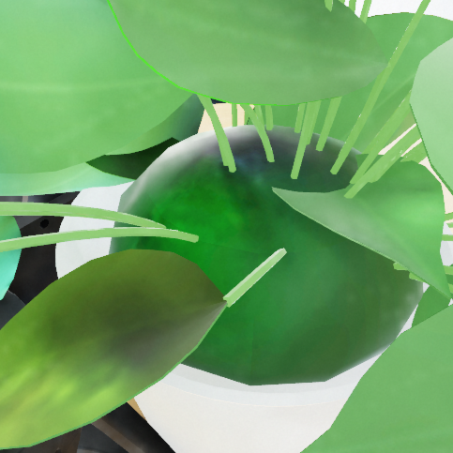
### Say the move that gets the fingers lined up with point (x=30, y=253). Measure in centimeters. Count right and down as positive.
[-8.8, -0.9]

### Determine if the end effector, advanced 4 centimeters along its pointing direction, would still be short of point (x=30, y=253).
yes

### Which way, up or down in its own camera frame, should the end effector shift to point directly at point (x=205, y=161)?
up

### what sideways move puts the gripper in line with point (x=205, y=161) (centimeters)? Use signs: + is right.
-1.6

